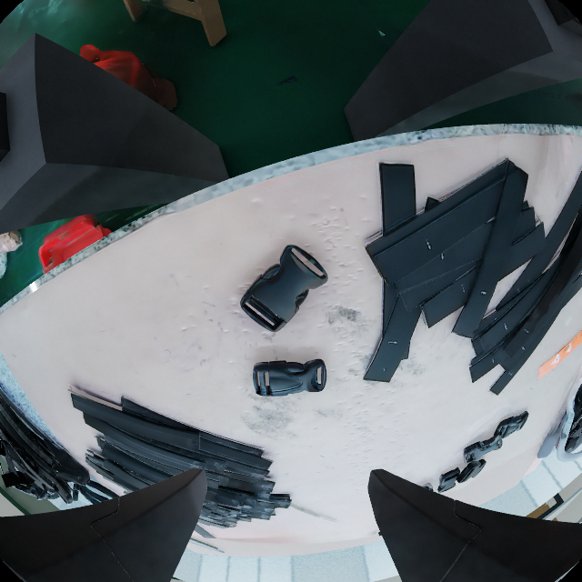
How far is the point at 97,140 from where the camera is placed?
0.181 m

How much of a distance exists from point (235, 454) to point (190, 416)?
0.164 ft

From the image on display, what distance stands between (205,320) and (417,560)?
0.503 feet

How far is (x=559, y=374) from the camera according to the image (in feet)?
0.639

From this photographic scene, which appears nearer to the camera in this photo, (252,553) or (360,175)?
(360,175)

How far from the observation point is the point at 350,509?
0.820 feet

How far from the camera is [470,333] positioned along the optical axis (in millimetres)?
160

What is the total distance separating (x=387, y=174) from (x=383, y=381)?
133 millimetres

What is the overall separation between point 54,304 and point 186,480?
0.582 ft

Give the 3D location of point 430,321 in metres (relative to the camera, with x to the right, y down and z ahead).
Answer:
(0.089, 0.019, 0.157)

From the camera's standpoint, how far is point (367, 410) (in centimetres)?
18.7

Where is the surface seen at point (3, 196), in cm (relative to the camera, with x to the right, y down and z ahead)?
(-23.3, -7.6, 12.1)

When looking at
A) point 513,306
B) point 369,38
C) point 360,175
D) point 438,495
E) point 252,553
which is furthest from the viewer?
point 369,38

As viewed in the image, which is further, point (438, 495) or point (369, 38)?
point (369, 38)

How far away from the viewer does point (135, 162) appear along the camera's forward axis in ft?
0.821

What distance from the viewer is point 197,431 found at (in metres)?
0.187

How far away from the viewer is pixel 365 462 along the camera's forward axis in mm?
212
